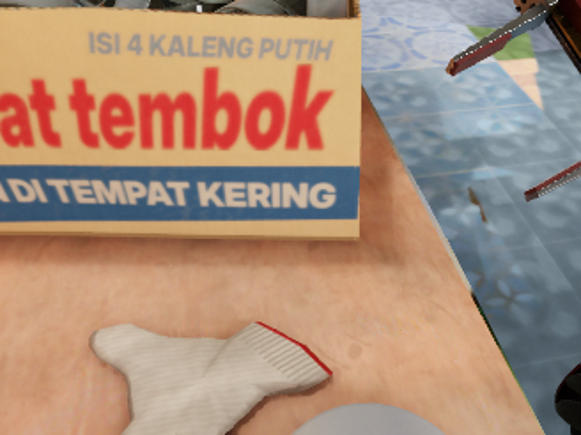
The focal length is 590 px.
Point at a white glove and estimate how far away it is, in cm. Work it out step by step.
Position in the image: (216, 379)
Opposite edges: (125, 379), (327, 377)
Apparent size = sqrt((327 - 125)^2 + (379 - 377)^2) = 202 px
True size ≈ 12.8 cm
Distance = focal length * true size / apparent size = 590 * 12.8 / 202 = 37.4 cm
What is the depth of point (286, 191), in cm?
45.5
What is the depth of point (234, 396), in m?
0.364
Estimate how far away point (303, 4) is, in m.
0.562
